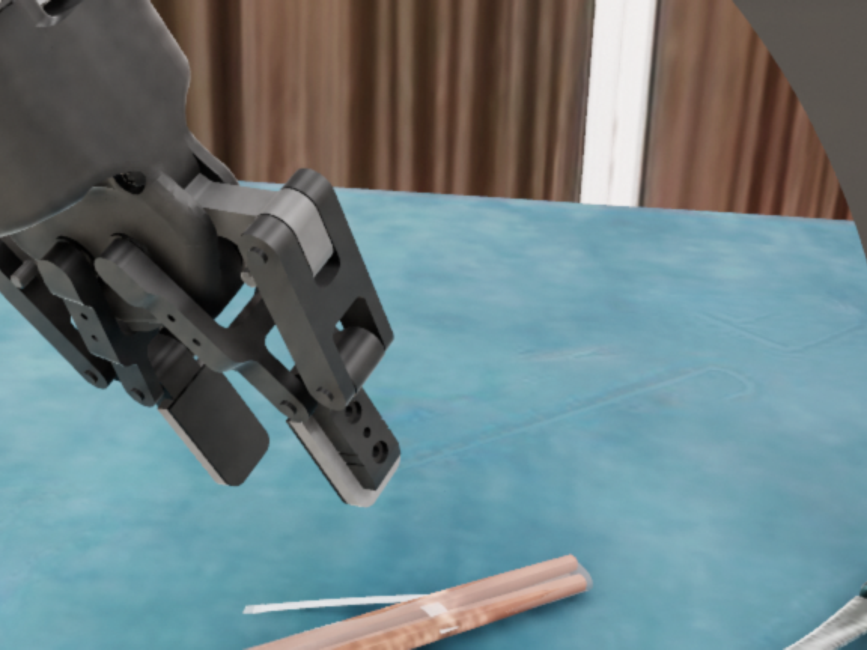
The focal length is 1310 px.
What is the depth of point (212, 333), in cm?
33.4
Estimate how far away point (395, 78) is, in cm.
117.8
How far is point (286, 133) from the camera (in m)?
1.18
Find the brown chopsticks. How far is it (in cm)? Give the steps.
Pixel: (483, 598)
Endpoints: (301, 632), (592, 585)
Size in the image = √((592 - 301)² + (632 - 585)²) = 295 px
Real size ≈ 12.1 cm
Distance = focal length · real size / size in the image = 1310 · 12.1 / 295 = 53.7 cm
